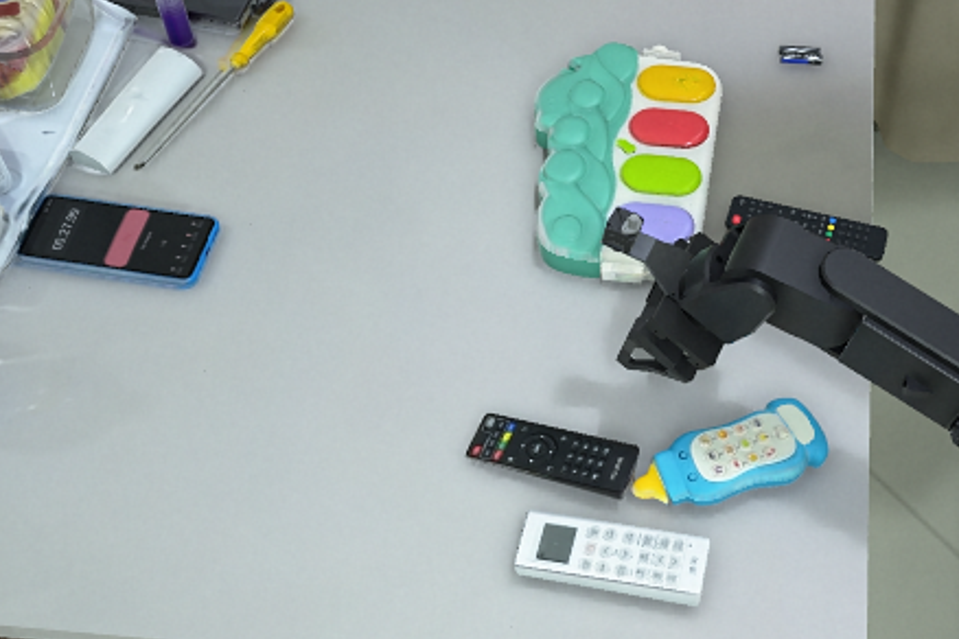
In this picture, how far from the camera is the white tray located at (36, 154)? Approx. 1.52m.
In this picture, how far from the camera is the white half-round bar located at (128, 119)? Approx. 1.53m.
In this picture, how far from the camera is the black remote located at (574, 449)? Approx. 1.32m.
